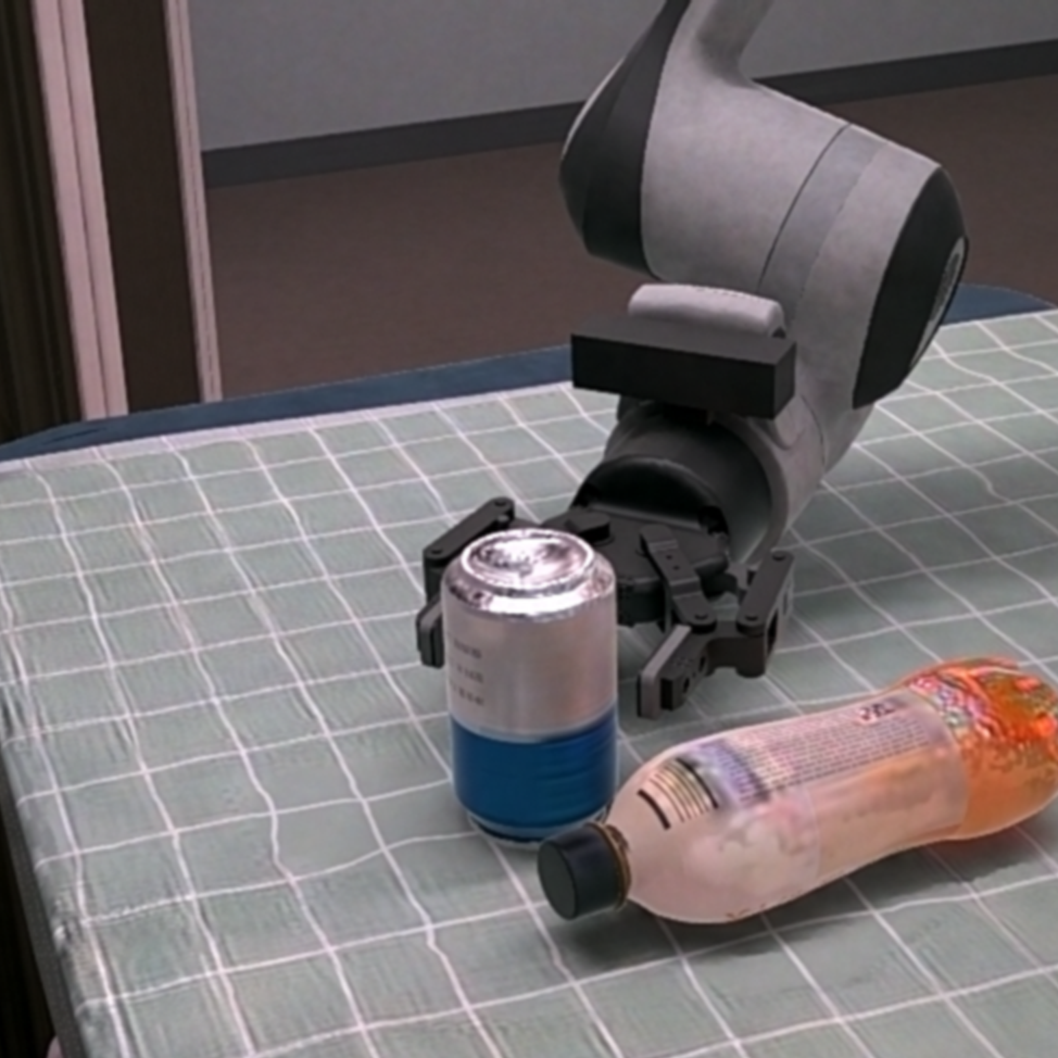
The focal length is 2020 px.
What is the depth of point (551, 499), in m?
1.054
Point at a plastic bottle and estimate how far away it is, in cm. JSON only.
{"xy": [968, 766], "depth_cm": 73.1}
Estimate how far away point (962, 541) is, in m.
0.988
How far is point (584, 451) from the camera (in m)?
1.106
